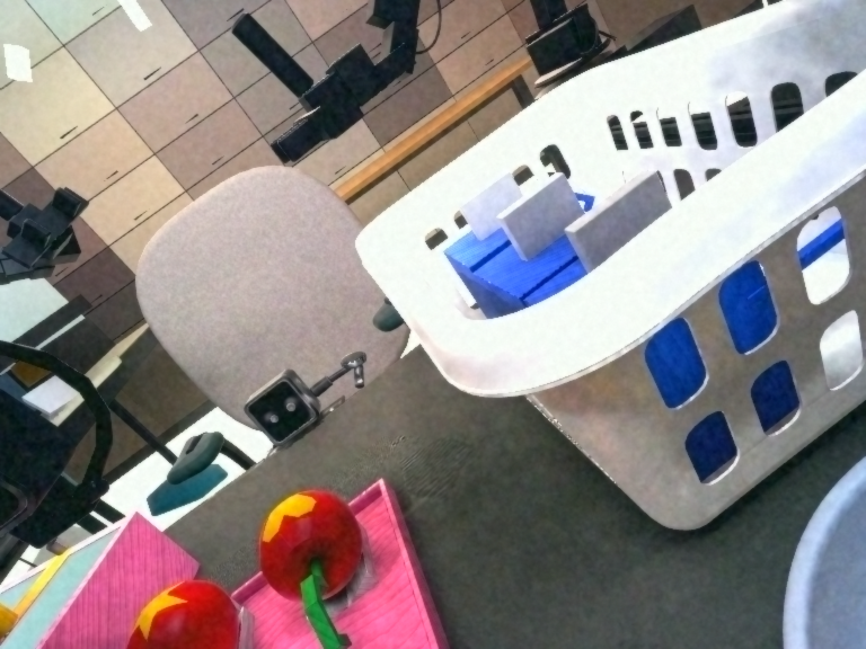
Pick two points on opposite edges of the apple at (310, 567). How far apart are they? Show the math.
Actual span ≈ 4.1 cm
Endpoints: (260, 562), (353, 573)
Span in the image = sqrt((353 - 260)^2 + (573 - 562)^2) = 94 px
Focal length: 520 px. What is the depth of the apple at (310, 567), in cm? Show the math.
Distance from the camera = focal length * actual span / span in the image = 520 * 4.1 / 94 = 22.7 cm
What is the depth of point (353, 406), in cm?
42.3
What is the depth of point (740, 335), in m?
0.17
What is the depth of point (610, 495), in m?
0.21
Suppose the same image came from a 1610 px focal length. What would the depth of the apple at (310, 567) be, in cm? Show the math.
Distance from the camera = focal length * actual span / span in the image = 1610 * 4.1 / 94 = 70.2 cm
